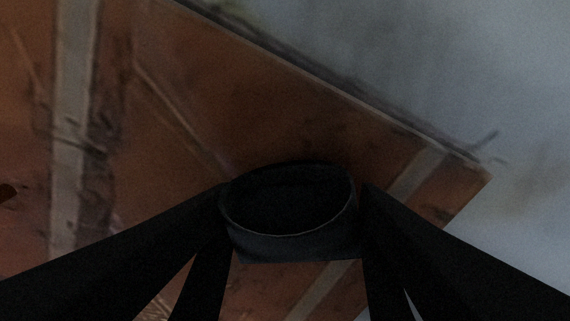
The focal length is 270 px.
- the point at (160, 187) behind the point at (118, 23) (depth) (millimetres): 23
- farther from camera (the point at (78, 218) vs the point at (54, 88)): point at (78, 218)
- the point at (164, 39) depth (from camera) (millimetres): 80
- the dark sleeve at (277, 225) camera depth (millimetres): 84
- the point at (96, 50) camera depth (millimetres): 83
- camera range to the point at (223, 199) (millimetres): 72
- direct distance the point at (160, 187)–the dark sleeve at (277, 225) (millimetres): 47
